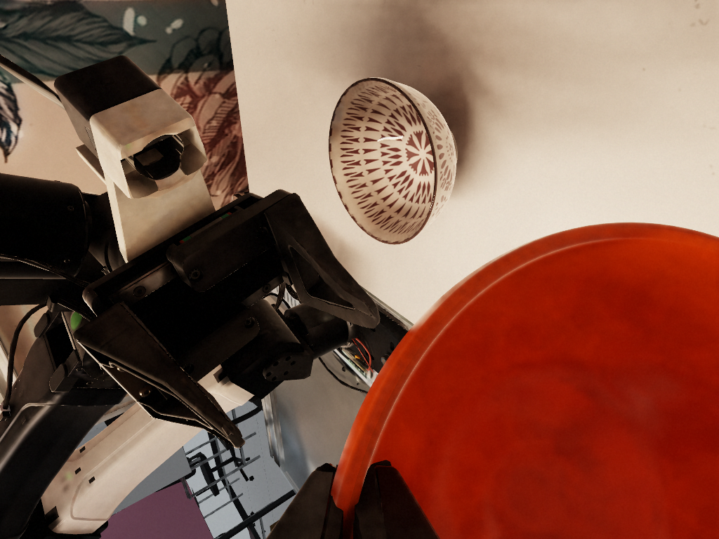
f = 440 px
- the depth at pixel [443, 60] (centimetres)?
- 30.9 cm.
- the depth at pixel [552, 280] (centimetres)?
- 9.1 cm.
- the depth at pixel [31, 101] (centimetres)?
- 51.7 cm.
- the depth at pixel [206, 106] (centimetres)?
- 63.5 cm.
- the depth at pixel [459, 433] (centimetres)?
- 10.6 cm.
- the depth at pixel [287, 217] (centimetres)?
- 22.7 cm.
